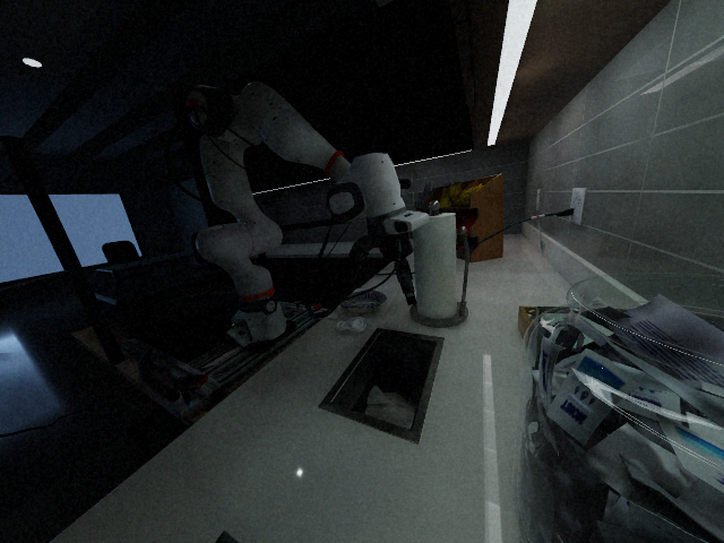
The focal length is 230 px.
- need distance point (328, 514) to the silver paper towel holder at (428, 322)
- approximately 45.0 centimetres
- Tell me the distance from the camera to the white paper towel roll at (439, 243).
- approximately 58.2 centimetres
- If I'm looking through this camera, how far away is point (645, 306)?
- approximately 21.0 centimetres
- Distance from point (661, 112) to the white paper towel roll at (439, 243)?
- approximately 45.4 centimetres
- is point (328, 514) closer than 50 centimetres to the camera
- yes
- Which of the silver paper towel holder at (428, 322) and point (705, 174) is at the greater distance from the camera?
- the silver paper towel holder at (428, 322)
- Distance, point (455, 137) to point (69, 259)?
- approximately 189.1 centimetres
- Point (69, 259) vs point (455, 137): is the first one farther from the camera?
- no
